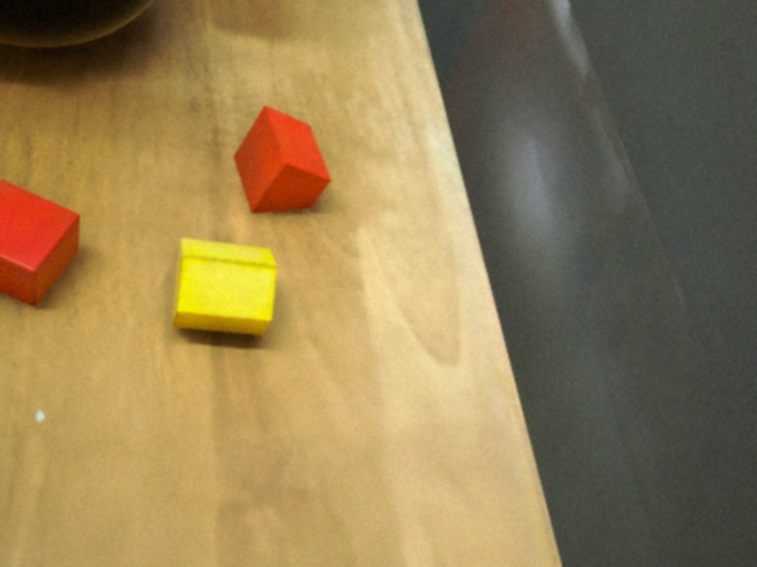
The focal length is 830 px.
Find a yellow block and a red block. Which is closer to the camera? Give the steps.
Yellow block: at (229, 294), depth ≈ 35.8 cm
Red block: at (275, 183), depth ≈ 41.1 cm
Compare the depths: 35.8 < 41.1
Closer: yellow block
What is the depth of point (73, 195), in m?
0.400
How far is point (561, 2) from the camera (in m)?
0.996
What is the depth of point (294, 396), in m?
0.373
